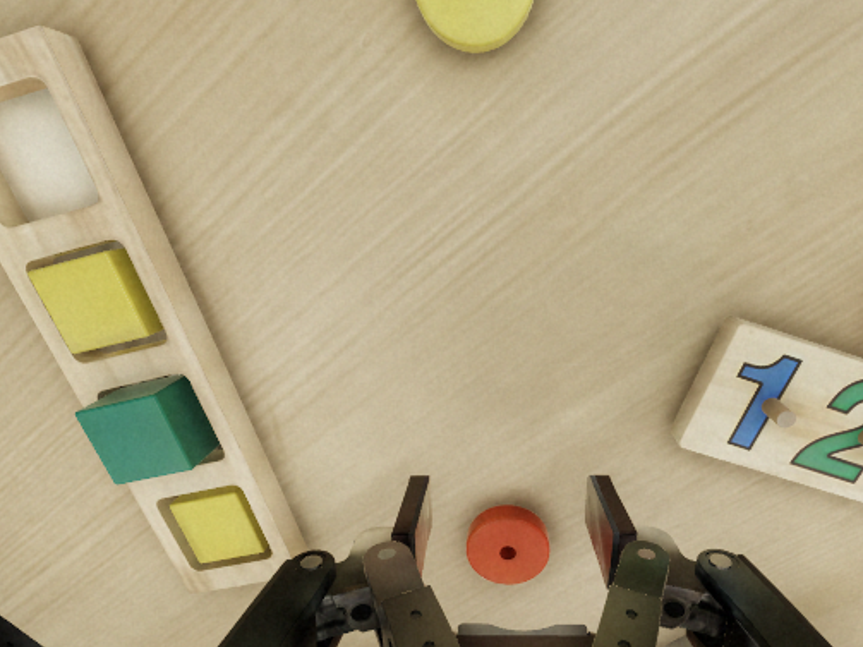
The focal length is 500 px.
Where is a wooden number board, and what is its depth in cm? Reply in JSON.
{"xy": [853, 443], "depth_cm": 19.4}
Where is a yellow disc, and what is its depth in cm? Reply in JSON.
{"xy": [496, 11], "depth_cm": 15.0}
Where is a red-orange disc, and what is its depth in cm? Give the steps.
Location: (520, 553)
Edges: (467, 544), (549, 544)
Span in the image = 549 - 467 = 82 px
Physical span ≈ 3.6 cm
Distance = focal length * physical span / span in the image = 500 * 3.6 / 82 = 22.0 cm
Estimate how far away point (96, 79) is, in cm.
16.9
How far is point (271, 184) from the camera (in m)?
0.179
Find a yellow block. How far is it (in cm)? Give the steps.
Location: (110, 299)
Edges: (53, 321), (140, 279)
Span in the image = sqrt((140 - 53)^2 + (321 - 279)^2) = 97 px
Physical span ≈ 3.4 cm
Distance = focal length * physical span / span in the image = 500 * 3.4 / 97 = 17.5 cm
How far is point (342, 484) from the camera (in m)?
0.223
